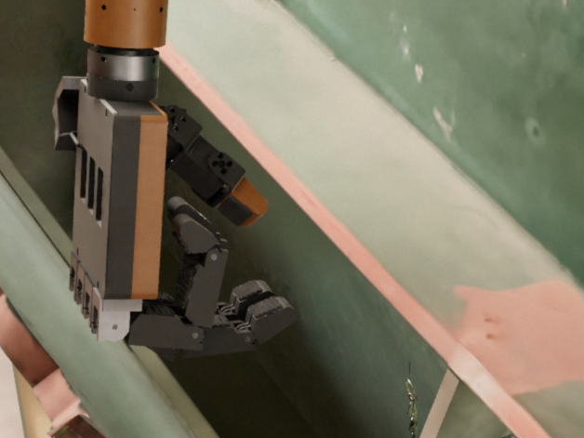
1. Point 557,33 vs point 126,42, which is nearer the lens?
point 126,42
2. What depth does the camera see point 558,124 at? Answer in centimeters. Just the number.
130
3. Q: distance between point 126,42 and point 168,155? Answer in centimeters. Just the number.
17
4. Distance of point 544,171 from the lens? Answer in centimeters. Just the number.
135
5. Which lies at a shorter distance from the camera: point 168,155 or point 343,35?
point 168,155
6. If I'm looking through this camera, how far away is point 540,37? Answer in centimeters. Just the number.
128
